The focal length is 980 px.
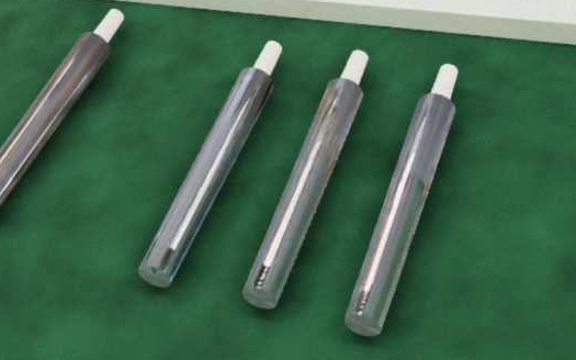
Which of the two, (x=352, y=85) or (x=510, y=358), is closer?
(x=510, y=358)

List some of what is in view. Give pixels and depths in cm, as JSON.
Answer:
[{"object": "clear tube", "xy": [66, 81], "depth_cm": 45.0}]

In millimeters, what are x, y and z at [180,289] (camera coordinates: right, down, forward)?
(-41, 42, 376)

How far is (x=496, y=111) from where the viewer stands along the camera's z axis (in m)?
0.412

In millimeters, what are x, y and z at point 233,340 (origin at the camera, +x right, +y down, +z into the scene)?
(-20, 58, 356)

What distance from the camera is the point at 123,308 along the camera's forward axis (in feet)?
1.227

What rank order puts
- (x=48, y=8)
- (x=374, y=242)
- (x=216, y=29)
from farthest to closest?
(x=48, y=8), (x=216, y=29), (x=374, y=242)

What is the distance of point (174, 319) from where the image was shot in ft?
1.203

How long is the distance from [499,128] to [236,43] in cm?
13.8

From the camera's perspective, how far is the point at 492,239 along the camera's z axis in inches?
14.48

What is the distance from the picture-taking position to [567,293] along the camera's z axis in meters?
0.346

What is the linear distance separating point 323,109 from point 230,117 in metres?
0.039

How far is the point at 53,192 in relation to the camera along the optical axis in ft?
1.386

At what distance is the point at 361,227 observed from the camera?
382 mm

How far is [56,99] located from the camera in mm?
444

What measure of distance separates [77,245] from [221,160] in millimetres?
68

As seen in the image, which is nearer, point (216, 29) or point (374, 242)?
point (374, 242)

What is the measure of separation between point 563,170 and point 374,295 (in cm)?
9.9
